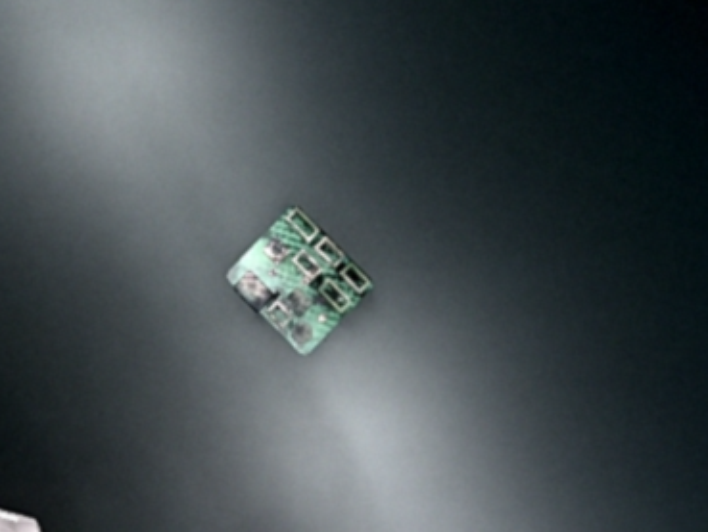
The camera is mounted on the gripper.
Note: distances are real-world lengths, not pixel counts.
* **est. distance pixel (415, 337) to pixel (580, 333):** 1.4 inches
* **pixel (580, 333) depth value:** 10.4 inches
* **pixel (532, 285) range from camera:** 10.4 inches
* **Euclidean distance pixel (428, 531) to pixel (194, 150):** 3.9 inches
